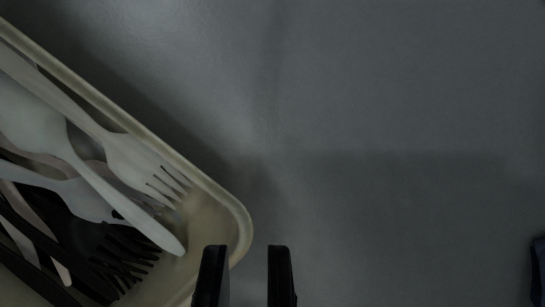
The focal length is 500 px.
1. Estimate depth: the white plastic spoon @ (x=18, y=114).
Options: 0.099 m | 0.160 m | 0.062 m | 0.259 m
0.259 m
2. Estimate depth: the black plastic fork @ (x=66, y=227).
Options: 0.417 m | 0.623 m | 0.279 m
0.279 m
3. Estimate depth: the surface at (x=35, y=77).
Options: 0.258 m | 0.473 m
0.258 m
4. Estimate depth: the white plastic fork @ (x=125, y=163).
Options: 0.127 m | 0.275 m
0.275 m
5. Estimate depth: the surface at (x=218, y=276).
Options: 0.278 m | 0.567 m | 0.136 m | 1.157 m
0.136 m
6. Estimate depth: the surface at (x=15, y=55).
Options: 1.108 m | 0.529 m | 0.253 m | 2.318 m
0.253 m
